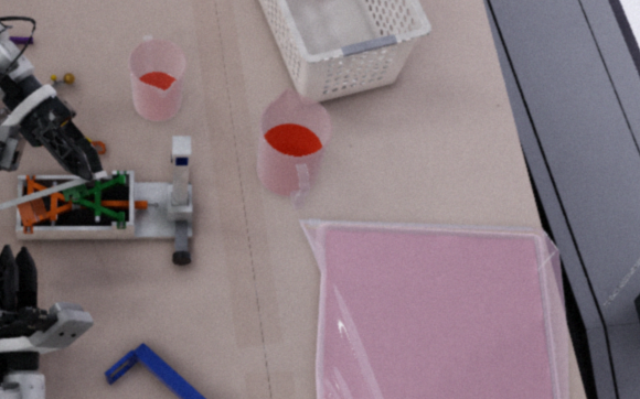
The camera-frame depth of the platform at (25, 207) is 1.5 meters.
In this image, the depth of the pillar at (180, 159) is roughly 1.5 meters.
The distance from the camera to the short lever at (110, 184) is 1.6 meters.
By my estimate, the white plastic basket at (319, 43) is 1.8 meters from the camera.
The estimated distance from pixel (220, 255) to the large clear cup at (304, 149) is 0.2 meters.
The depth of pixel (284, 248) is 1.6 meters.
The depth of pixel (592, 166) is 2.1 meters.
